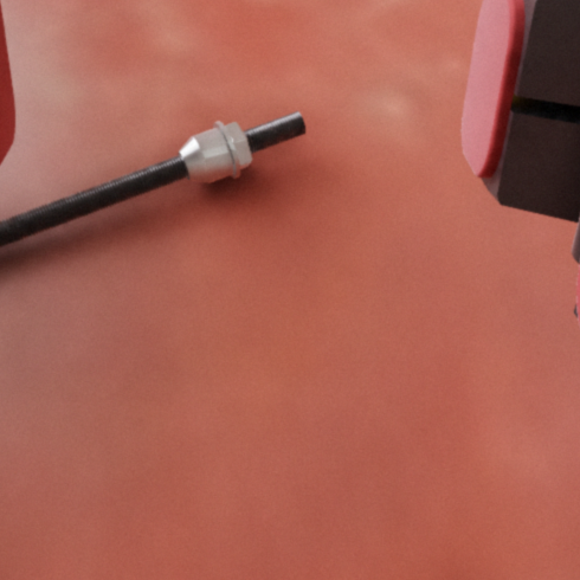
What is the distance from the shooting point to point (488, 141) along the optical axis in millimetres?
138

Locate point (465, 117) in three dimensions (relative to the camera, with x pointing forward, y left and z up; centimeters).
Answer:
(15.9, -3.8, 3.7)

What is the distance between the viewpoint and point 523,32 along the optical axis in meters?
0.13

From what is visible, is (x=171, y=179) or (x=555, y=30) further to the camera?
(x=171, y=179)

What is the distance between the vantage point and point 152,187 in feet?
0.79

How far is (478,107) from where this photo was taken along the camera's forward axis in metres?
0.15

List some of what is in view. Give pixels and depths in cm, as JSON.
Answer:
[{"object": "dark axle rod", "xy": [231, 156], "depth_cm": 24.2}]

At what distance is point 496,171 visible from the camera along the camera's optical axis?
140mm

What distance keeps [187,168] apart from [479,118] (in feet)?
0.39

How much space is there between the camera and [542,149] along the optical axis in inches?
5.17

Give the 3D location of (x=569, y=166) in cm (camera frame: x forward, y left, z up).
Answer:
(13.0, -4.9, 2.2)

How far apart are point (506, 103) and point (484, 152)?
0.42 inches

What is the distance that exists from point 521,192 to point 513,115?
0.01 m

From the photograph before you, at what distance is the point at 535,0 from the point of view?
123 mm

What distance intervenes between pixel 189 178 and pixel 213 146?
0.045 ft

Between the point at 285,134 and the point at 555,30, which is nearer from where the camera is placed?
the point at 555,30

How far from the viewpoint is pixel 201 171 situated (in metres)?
0.24
